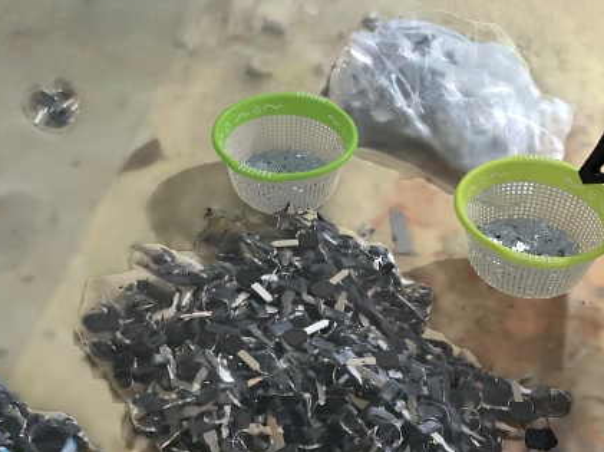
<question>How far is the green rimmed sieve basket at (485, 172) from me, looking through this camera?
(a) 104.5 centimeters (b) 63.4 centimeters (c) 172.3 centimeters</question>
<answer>a</answer>
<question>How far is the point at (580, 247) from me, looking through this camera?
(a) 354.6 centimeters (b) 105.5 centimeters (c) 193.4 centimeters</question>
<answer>b</answer>
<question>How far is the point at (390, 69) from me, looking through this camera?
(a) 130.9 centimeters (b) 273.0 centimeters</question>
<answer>a</answer>
